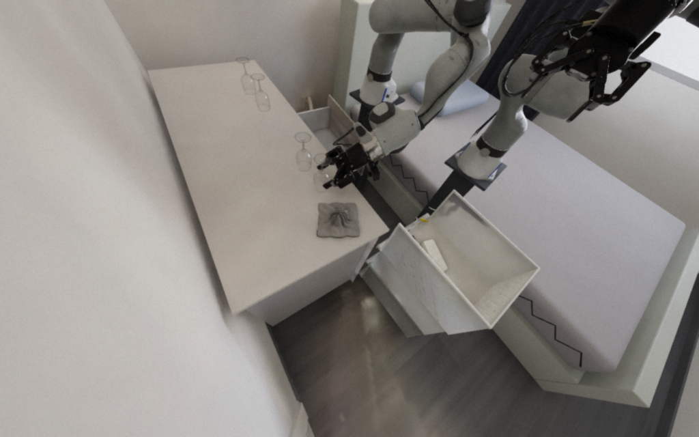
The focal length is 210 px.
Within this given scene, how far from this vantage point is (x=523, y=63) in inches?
24.14

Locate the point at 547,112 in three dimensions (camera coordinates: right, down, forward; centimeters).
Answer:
(59.5, -32.0, 63.2)

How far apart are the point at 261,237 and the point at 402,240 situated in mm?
479

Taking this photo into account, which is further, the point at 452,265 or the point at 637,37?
the point at 452,265

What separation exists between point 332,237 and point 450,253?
612 mm

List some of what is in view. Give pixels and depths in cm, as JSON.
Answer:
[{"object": "grey cloth", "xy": [336, 217], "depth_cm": 64.8}, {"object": "clear wine glass", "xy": [323, 161], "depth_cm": 65.0}, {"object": "white open-topped container", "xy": [465, 303], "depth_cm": 64.1}]

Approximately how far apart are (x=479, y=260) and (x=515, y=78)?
66.8cm

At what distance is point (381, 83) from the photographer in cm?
99.0

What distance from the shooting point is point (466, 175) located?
88.1 centimetres

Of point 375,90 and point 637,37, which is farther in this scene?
point 375,90

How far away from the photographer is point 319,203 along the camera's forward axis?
70.4cm

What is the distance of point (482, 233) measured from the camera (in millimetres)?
845

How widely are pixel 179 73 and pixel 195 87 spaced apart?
144mm

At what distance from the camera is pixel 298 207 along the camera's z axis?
0.686 m

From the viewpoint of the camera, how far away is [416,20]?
753mm

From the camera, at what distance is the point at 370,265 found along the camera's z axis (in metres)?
1.107

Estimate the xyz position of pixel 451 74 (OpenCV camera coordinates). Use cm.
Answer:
(30.2, -42.7, 62.1)

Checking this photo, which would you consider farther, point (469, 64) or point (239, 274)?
point (469, 64)
